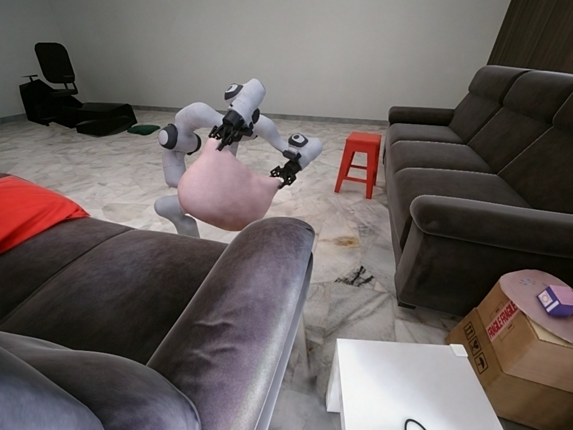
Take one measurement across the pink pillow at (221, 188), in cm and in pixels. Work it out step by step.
Physical span ≈ 40.3 cm
Edges: (188, 168), (264, 216)
Apparent span = √((264 − 188)² + (216 − 168)²) = 90 px
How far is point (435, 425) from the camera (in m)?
0.543
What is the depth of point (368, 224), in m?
1.781
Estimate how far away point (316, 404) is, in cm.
87.2
